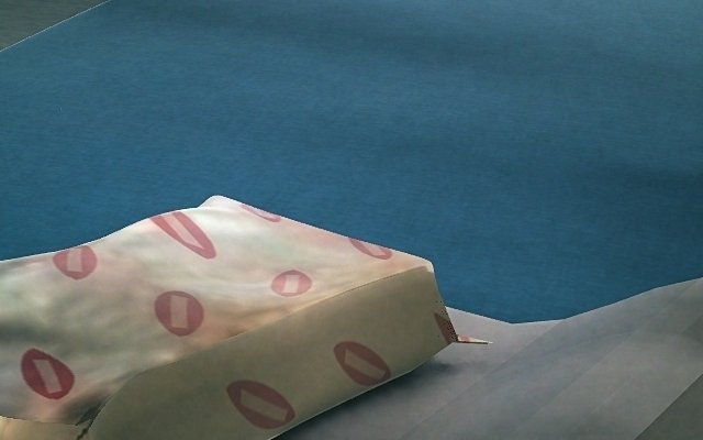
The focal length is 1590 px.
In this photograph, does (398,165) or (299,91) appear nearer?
(398,165)

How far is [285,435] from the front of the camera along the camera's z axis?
391 millimetres

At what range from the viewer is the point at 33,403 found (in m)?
0.333

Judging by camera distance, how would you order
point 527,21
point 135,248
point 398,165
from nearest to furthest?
point 135,248 < point 398,165 < point 527,21

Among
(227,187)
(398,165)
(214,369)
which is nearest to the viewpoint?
(214,369)

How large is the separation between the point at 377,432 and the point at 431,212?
20.8cm

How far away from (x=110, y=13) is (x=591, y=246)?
1.335 ft

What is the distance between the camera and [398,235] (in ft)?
1.840

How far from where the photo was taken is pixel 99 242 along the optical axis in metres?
0.388

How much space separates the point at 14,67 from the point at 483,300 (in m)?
0.330

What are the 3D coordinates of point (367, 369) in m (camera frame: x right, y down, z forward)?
(0.004, 0.038, 0.407)

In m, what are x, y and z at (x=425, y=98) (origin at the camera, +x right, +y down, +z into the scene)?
(0.035, -0.058, 0.755)

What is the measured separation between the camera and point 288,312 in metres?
0.374

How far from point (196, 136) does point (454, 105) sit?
0.469ft

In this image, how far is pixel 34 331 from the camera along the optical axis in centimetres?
35.2

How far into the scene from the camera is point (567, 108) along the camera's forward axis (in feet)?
2.488

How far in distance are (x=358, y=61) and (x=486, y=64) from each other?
6.9cm

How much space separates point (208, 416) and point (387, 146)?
0.326 metres

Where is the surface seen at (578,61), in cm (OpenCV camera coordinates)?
(12.3, -8.6, 86.2)

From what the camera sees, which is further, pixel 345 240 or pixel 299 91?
pixel 299 91

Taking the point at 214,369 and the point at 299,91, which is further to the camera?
the point at 299,91

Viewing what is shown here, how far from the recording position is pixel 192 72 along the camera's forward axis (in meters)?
0.770

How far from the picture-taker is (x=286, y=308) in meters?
0.376
